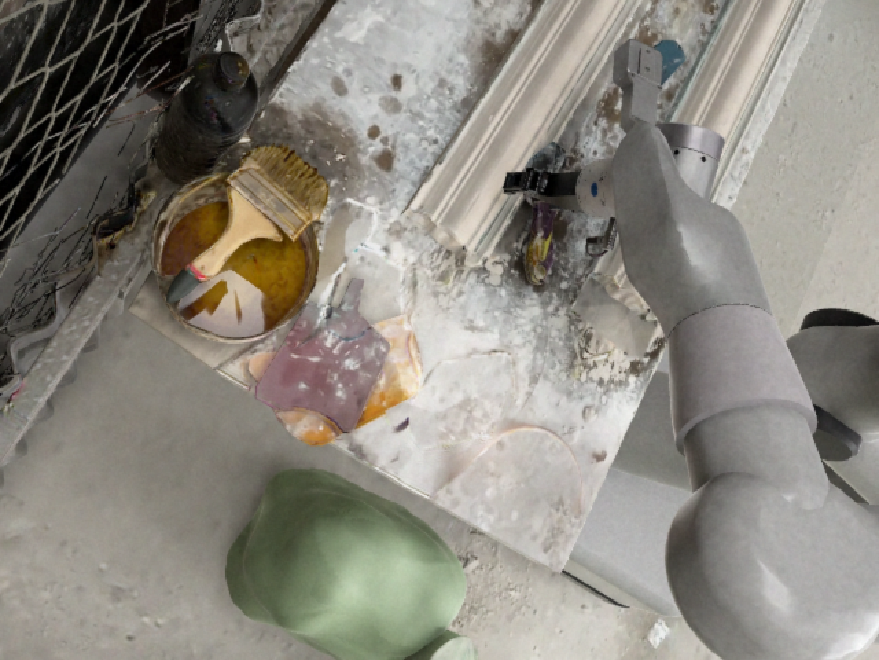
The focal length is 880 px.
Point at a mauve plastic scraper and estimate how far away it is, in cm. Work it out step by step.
Pixel: (327, 345)
Endpoints: (305, 408), (361, 295)
Apparent size = sqrt((361 - 305)**2 + (408 - 295)**2) = 126 px
Actual size ~ 13.6 cm
Depth = focal length * actual size / apparent size = 880 * 13.6 / 126 = 95.0 cm
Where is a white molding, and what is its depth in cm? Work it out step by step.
Pixel: (515, 134)
Endpoints: (483, 89), (560, 139)
Apparent size = sqrt((560 - 483)**2 + (139 - 89)**2) = 92 px
Actual size ~ 11.3 cm
Depth = focal length * actual size / apparent size = 880 * 11.3 / 92 = 108.1 cm
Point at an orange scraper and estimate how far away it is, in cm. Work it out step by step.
Pixel: (393, 378)
Endpoints: (388, 409), (401, 313)
Apparent size = sqrt((401 - 388)**2 + (409 - 313)**2) = 97 px
Actual size ~ 10.7 cm
Depth = focal length * actual size / apparent size = 880 * 10.7 / 97 = 97.1 cm
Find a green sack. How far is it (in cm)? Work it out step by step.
Pixel: (392, 571)
Endpoints: (328, 655), (400, 504)
Apparent size = sqrt((400 - 328)**2 + (655 - 504)**2) = 167 px
Actual size ~ 24.0 cm
Depth = focal length * actual size / apparent size = 880 * 24.0 / 167 = 126.5 cm
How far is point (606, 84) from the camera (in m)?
1.12
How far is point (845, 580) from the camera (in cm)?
50.0
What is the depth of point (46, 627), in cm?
144.8
